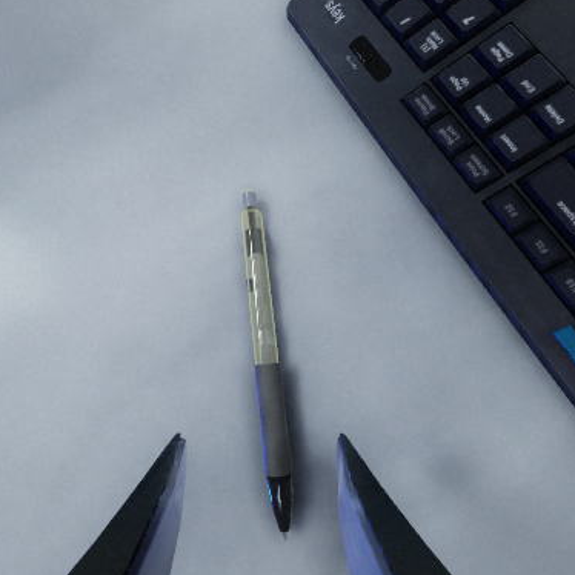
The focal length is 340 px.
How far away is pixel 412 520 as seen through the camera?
138 millimetres

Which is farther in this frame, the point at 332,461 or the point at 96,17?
the point at 96,17

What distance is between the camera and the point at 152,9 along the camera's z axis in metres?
0.180

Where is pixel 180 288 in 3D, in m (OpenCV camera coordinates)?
(-0.049, 0.000, 0.148)

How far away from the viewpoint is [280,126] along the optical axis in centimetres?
17.0

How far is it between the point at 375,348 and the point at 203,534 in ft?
0.326

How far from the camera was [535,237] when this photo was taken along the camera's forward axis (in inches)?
5.87

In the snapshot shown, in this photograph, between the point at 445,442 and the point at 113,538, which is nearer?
the point at 113,538

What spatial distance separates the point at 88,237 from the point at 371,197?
0.447 ft

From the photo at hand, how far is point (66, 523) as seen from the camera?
12.6 cm

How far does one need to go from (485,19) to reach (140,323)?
8.08 inches

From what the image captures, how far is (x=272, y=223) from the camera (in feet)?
0.521

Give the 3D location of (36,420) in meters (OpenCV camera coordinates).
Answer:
(-0.104, 0.054, 0.132)

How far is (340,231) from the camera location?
0.161 metres

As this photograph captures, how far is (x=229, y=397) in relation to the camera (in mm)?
141

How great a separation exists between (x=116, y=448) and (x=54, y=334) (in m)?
0.055

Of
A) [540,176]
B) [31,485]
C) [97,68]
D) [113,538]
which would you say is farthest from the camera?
[97,68]

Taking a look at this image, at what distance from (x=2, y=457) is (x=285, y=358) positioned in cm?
12.0

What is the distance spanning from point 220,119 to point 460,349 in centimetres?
15.8

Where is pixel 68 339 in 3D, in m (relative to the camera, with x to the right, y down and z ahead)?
(-0.096, 0.022, 0.140)

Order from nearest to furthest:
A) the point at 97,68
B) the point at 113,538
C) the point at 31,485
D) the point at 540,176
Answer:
the point at 113,538
the point at 31,485
the point at 540,176
the point at 97,68

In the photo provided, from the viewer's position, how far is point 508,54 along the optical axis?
152mm

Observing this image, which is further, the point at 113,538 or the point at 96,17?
the point at 96,17
